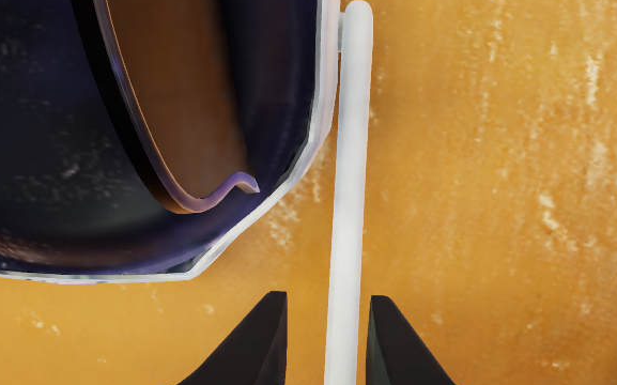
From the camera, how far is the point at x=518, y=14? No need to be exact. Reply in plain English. The depth is 21 cm.
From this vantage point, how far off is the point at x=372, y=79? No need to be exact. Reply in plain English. Estimated at 22 cm.
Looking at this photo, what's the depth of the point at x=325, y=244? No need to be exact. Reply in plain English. 22 cm or so.
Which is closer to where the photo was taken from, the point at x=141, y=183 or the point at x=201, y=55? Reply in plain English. The point at x=201, y=55, I think.
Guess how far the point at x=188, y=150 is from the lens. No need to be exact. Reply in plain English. Approximately 10 cm.
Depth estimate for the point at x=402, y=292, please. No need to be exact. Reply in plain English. 22 cm.
